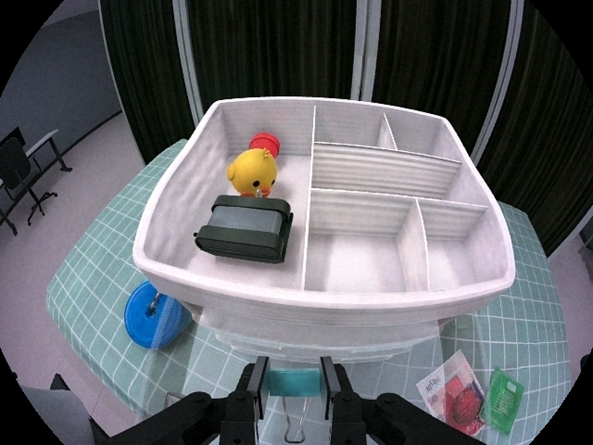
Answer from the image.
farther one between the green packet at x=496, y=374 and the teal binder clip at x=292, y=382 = green packet
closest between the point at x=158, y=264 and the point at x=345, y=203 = point at x=158, y=264
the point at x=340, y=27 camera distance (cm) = 47.1
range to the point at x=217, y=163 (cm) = 17.6
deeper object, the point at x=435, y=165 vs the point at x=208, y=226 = point at x=435, y=165
